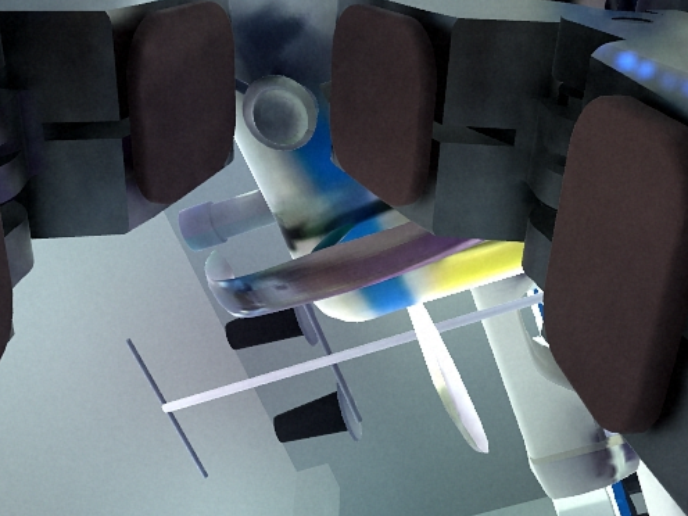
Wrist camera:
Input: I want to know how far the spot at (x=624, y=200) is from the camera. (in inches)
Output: 2.6in.
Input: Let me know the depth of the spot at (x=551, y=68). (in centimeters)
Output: 10.2cm.
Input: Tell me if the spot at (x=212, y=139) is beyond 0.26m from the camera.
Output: No.
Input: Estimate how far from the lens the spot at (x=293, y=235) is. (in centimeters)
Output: 18.3cm.
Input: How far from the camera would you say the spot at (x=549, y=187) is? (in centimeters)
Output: 9.9cm.
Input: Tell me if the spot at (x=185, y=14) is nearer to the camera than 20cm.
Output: Yes.
